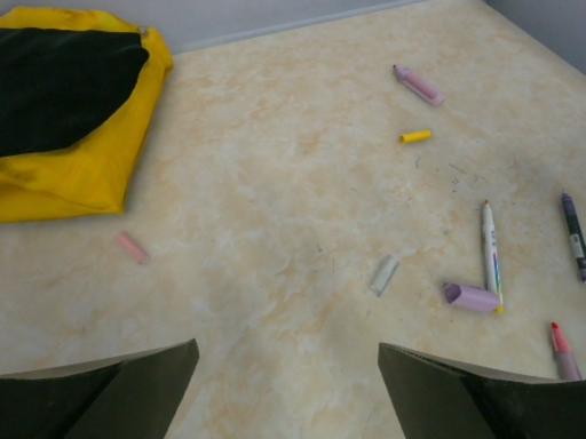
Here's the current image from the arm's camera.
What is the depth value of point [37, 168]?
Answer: 19.8 cm
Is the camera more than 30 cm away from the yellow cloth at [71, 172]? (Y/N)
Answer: N
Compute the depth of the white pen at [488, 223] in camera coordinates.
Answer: 26.6 cm
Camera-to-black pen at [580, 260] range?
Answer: 25.6 cm
